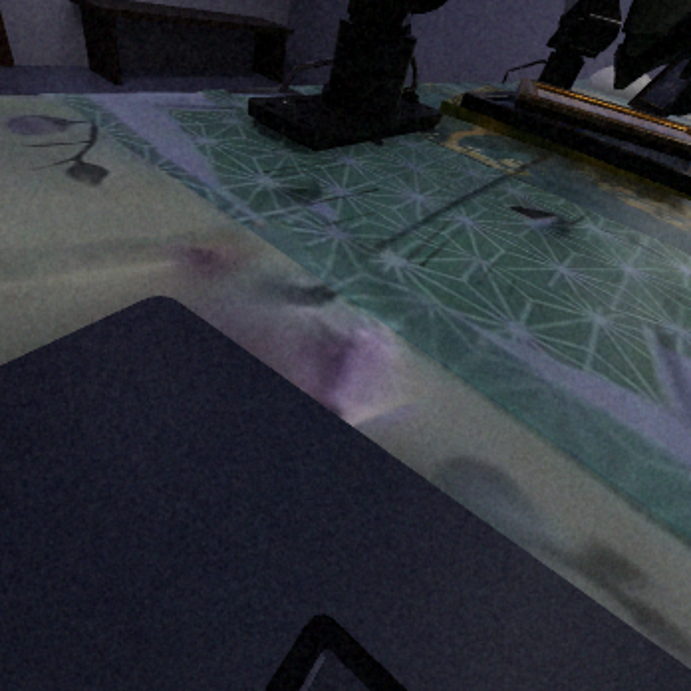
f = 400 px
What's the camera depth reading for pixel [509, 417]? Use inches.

Approximately 5.3 inches.

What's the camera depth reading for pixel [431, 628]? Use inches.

Approximately 2.7 inches.

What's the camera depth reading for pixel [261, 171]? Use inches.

Approximately 8.6 inches.

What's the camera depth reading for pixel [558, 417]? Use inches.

Approximately 5.5 inches.

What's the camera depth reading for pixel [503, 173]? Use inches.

Approximately 12.4 inches.

